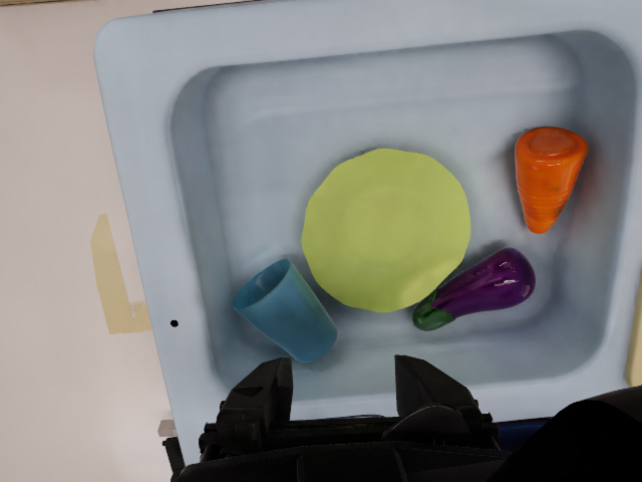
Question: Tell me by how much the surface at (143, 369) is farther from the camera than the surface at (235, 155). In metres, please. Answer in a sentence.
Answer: With the surface at (235, 155) set to zero depth, the surface at (143, 369) sits at 0.165 m.

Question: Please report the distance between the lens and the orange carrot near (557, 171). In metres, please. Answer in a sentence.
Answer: The depth of the orange carrot near (557, 171) is 0.219 m.

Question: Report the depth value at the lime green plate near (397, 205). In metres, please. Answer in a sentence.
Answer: The distance between the lens and the lime green plate near (397, 205) is 0.254 m.

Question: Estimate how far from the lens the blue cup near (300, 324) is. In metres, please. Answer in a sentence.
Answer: Seen from the camera, the blue cup near (300, 324) lies at a depth of 0.246 m.

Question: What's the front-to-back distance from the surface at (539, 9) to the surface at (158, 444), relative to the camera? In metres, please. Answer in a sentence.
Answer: Relative to the surface at (539, 9), the surface at (158, 444) is further back by 0.262 m.

